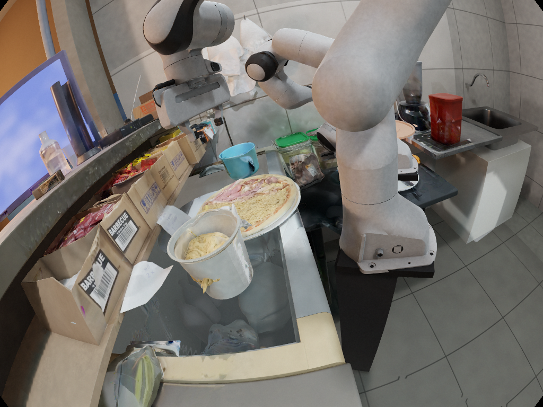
Which one is closer to the lens, the white paper slip near (149,282) or the tall dark dispenser near (71,126), in this image?
the white paper slip

Which one is closer to the lens, point (393,77) or point (329,299), in this image?
point (393,77)

Which one is closer to the lens, point (419,40) or point (211,35), in this image?
point (419,40)

Which one is closer to the lens, point (194,102) or point (395,80), in this image?
point (395,80)

